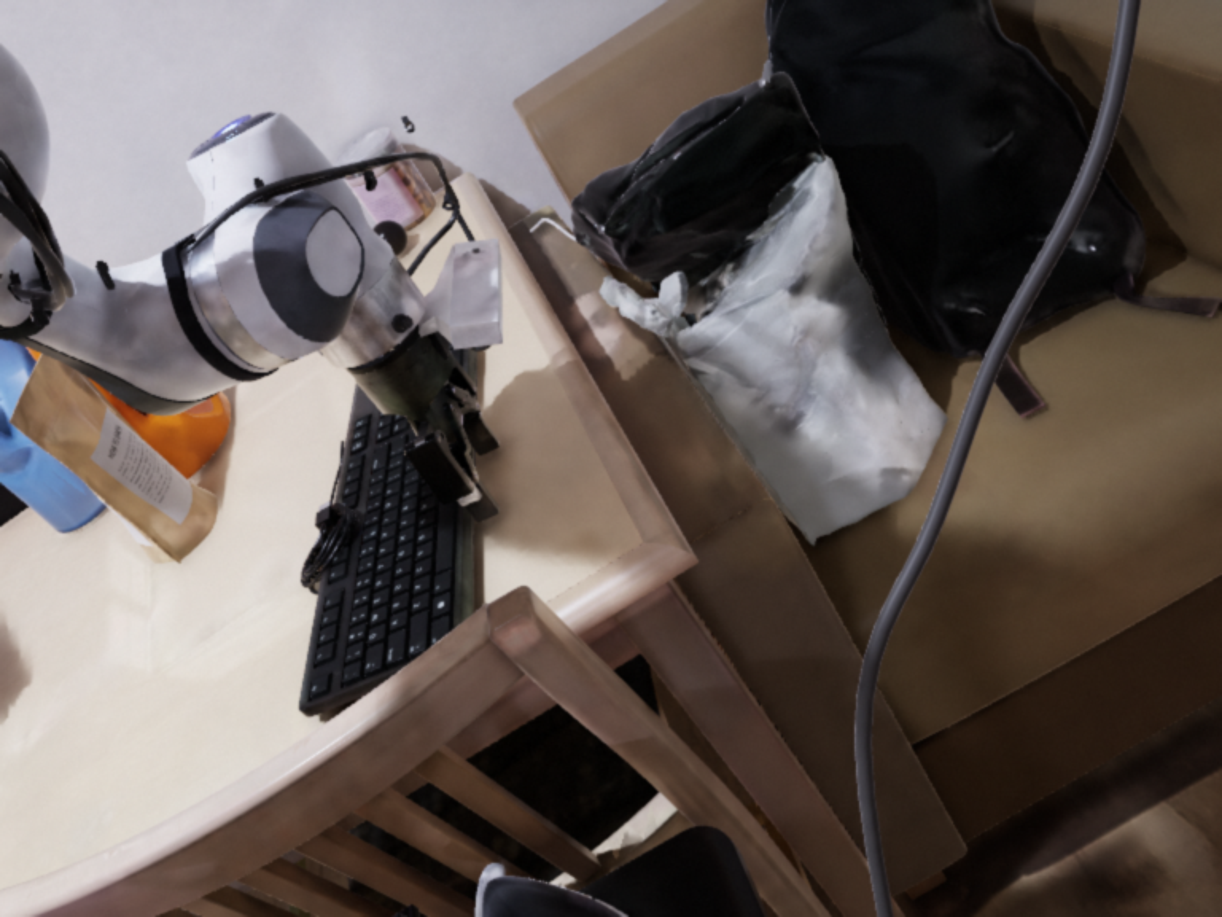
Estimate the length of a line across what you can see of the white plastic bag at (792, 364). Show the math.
Actual size ≈ 30.4 cm
Endpoints: (731, 254), (874, 510)
Size in pixels = √((874 − 731)² + (510 − 254)²) = 293 px
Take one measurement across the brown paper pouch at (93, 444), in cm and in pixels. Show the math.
Actual size ≈ 22.2 cm
Endpoints: (27, 383), (200, 543)
Size in pixels = √((200 − 27)² + (543 − 383)²) = 236 px
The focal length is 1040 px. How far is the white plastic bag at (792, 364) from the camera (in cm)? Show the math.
Depth = focal length × actual size ÷ size in pixels = 1040 × 30.4 ÷ 293 = 107.9 cm
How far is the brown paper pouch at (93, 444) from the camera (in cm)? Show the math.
Depth = focal length × actual size ÷ size in pixels = 1040 × 22.2 ÷ 236 = 97.8 cm
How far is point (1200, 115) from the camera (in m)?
1.010
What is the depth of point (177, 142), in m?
1.356
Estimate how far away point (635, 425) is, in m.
0.988
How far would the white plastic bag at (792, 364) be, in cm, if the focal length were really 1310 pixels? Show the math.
Depth = focal length × actual size ÷ size in pixels = 1310 × 30.4 ÷ 293 = 135.9 cm
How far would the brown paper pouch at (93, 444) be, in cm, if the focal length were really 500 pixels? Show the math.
Depth = focal length × actual size ÷ size in pixels = 500 × 22.2 ÷ 236 = 47.0 cm
